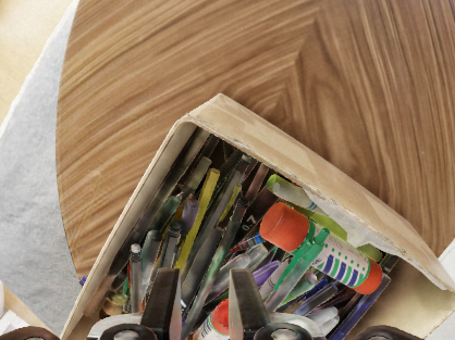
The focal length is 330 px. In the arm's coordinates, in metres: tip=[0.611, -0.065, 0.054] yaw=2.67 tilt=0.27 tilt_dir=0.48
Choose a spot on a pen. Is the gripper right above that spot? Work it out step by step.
Pen: at (310, 255)
Where the gripper would land: (234, 174)
Gap right in the picture ~ 0.049 m
Gap up in the picture ~ -0.029 m
Picture right, in the arm's axes = (cos(yaw), sin(yaw)) = (cos(2.67), sin(2.67)) = (-0.891, 0.454)
Picture up, in the arm's axes = (-sin(yaw), cos(yaw)) = (-0.454, -0.891)
Move = gap right * picture right + gap up * picture up = 0.049 * (-0.891, 0.454) + (-0.029) * (-0.454, -0.891) = (-0.030, 0.048) m
Goal = tip + move = (0.611, -0.065) + (-0.030, 0.048) = (0.581, -0.017) m
Length of the move = sqrt((-0.030)**2 + 0.048**2) = 0.057 m
Lined up (within 0.02 m)? 0.057 >= 0.02, so no
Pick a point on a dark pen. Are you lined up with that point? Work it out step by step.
Dark pen: at (168, 181)
Where the gripper would land: (234, 174)
Gap right in the picture ~ -0.042 m
Gap up in the picture ~ -0.003 m
Picture right, in the arm's axes = (cos(yaw), sin(yaw)) = (cos(2.67), sin(2.67)) = (-0.891, 0.454)
Picture up, in the arm's axes = (-sin(yaw), cos(yaw)) = (-0.454, -0.891)
Move = gap right * picture right + gap up * picture up = -0.042 * (-0.891, 0.454) + (-0.003) * (-0.454, -0.891) = (0.039, -0.016) m
Goal = tip + move = (0.611, -0.065) + (0.039, -0.016) = (0.650, -0.081) m
Length of the move = sqrt(0.039**2 + (-0.016)**2) = 0.042 m
Lined up (within 0.02 m)? 0.042 >= 0.02, so no
